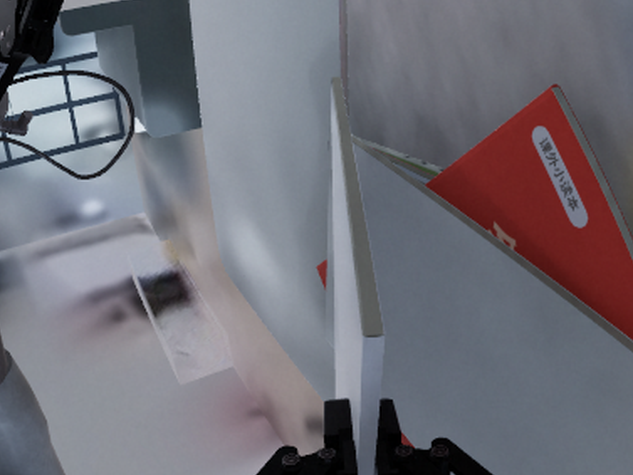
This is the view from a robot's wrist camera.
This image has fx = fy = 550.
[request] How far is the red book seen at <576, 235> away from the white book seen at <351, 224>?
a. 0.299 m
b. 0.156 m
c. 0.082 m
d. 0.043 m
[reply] c. 0.082 m
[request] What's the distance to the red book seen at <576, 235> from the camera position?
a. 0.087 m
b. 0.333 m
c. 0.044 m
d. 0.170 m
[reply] d. 0.170 m
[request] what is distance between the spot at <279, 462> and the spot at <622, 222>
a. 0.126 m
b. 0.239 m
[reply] a. 0.126 m
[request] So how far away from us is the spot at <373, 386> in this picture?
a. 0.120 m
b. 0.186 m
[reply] a. 0.120 m
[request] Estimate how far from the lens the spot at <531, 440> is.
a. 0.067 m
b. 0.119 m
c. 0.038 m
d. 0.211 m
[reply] d. 0.211 m
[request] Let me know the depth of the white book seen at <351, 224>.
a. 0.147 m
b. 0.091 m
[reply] a. 0.147 m
